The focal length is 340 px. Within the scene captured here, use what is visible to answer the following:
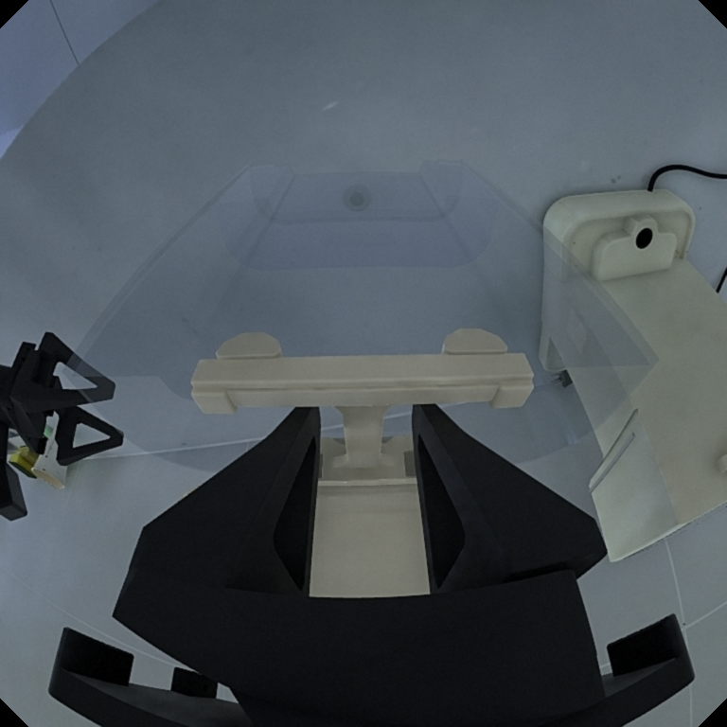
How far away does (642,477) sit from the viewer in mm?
181

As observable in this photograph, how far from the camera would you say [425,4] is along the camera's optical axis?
0.471ft

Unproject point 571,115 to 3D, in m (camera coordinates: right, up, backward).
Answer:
(0.179, 0.213, -0.199)

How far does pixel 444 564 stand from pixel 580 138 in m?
0.336

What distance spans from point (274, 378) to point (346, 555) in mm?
92

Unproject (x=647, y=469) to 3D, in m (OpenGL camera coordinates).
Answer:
(0.201, -0.076, -0.174)

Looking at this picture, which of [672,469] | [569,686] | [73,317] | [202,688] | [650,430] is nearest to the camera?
[569,686]

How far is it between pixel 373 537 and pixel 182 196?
30.7 cm

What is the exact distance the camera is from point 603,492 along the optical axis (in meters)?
0.253

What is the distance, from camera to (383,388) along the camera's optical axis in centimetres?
8.3

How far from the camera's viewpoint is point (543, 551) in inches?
1.57

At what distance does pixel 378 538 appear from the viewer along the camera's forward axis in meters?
0.131

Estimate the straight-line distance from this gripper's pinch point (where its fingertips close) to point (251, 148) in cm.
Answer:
24.0

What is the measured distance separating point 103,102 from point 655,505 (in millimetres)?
538

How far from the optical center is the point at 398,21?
0.512ft

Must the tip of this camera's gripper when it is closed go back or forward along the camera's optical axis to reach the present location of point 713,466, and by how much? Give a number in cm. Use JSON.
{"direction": "forward", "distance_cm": 2.1}

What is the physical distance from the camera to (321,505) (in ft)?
0.440

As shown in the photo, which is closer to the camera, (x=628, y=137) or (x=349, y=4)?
(x=349, y=4)

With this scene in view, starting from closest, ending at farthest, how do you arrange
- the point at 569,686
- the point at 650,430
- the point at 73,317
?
the point at 569,686 < the point at 650,430 < the point at 73,317

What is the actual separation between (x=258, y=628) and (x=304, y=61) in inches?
11.73

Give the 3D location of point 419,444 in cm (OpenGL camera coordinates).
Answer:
(1.8, -2.6, -10.5)

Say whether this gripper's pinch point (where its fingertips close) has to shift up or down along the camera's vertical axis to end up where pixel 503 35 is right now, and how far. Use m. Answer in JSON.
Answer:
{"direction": "up", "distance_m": 0.264}

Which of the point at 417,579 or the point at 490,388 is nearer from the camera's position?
the point at 490,388

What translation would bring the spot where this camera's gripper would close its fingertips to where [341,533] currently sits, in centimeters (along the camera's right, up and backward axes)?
(-1.0, -5.7, -1.4)

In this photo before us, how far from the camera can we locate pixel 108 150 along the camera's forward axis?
20.5 cm

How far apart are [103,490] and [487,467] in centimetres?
86.3

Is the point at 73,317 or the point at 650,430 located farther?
the point at 73,317
